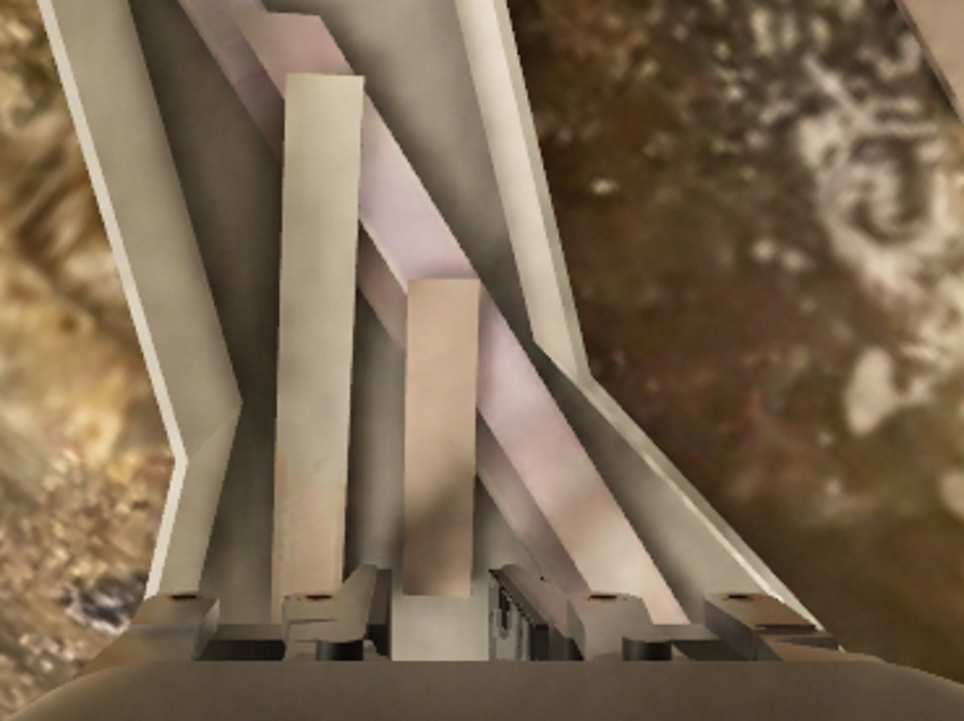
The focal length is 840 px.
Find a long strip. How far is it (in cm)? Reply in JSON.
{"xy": [320, 186], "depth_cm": 17.6}
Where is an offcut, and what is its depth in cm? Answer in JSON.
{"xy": [442, 346], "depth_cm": 18.0}
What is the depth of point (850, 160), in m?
0.187
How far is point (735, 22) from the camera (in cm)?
18.2
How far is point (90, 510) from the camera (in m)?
0.199
